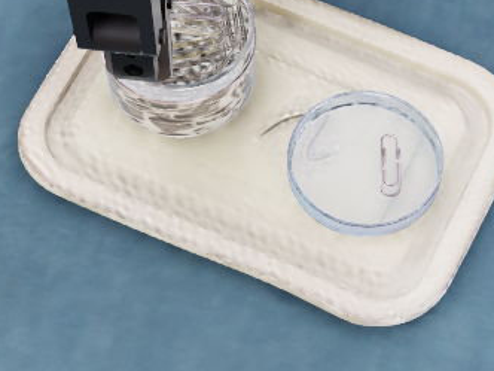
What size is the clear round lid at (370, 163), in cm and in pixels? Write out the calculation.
Actual span ≈ 6.1 cm
Opposite edges: (287, 163), (443, 163)
Span in pixels = 443 − 287 = 156 px
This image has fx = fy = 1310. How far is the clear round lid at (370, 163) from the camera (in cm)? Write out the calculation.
Distance from the camera = focal length × actual span ÷ span in pixels = 1310 × 6.1 ÷ 156 = 51.2 cm
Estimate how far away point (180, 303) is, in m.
0.500
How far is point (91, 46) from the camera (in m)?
0.392
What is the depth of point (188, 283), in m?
0.503
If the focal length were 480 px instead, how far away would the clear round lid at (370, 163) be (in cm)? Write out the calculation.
Distance from the camera = focal length × actual span ÷ span in pixels = 480 × 6.1 ÷ 156 = 18.8 cm
